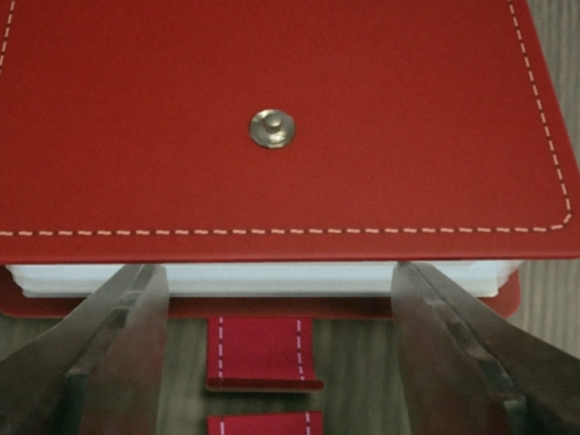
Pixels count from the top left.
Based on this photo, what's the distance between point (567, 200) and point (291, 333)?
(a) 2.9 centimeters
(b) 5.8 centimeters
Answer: (b)
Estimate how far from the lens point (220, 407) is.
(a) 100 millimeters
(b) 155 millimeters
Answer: (b)
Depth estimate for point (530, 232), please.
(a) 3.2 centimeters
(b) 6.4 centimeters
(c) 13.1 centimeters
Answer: (c)
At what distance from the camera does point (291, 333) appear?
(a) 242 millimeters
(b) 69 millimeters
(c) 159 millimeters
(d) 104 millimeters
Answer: (c)
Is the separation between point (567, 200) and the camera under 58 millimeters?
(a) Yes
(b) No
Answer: (b)
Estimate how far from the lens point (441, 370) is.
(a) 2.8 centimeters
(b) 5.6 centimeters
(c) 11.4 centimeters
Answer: (c)
